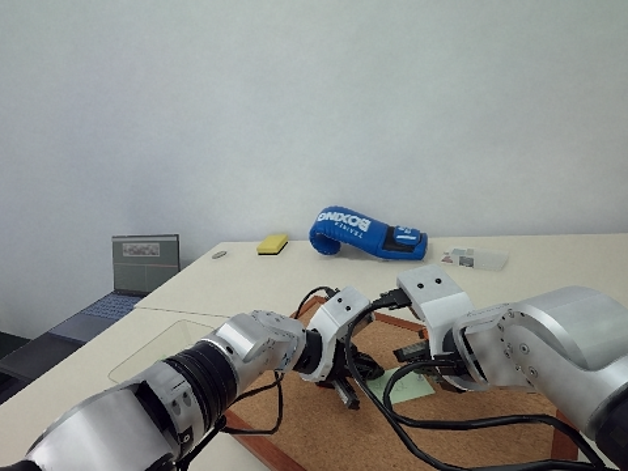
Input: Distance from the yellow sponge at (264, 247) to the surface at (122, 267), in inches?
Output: Around 27.0 inches
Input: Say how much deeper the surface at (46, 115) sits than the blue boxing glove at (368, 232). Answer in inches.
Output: Around 14.7 inches
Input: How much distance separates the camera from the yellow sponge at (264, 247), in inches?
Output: Around 36.0 inches
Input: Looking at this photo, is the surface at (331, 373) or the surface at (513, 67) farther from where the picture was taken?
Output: The surface at (513, 67)
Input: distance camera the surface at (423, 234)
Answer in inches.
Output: Around 30.7 inches
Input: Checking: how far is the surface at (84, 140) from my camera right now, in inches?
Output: Around 44.5 inches
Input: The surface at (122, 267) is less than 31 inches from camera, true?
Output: No
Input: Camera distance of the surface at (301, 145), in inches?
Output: Around 34.5 inches
